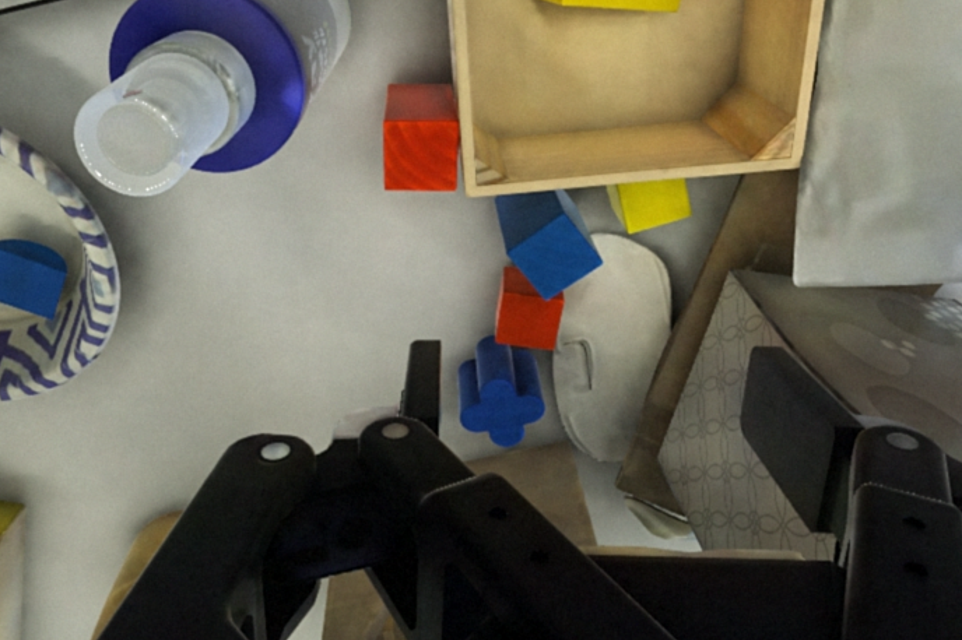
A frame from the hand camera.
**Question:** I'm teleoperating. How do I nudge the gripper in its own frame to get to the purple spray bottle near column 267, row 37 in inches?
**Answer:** Left 3.1 in / up 2.8 in / forward 1.6 in

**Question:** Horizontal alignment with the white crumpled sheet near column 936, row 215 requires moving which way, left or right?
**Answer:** Right

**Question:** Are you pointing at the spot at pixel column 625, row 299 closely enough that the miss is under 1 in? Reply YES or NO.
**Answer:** NO

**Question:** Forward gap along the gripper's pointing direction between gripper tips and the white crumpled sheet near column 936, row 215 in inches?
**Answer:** 4.3 in

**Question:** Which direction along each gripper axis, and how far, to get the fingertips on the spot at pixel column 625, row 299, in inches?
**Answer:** Right 2.3 in / down 2.4 in / forward 7.9 in

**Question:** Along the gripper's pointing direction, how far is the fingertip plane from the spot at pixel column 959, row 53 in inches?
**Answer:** 5.2 in

